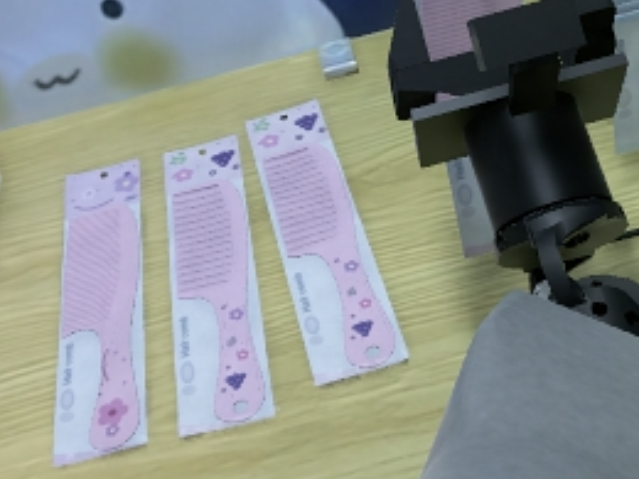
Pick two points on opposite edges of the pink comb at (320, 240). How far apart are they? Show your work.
Physical size ≈ 6.2 cm
Edge pixels: (277, 254), (365, 227)
Size in pixels = sqrt((365 - 277)^2 + (254 - 227)^2) = 92 px
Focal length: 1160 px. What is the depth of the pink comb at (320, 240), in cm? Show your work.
Distance = focal length * physical size / size in pixels = 1160 * 6.2 / 92 = 78.2 cm
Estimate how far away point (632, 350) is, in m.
0.431
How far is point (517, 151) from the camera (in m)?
0.529
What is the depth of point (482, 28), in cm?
47.4
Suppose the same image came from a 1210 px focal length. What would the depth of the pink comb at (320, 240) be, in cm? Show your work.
Distance = focal length * physical size / size in pixels = 1210 * 6.2 / 92 = 81.5 cm
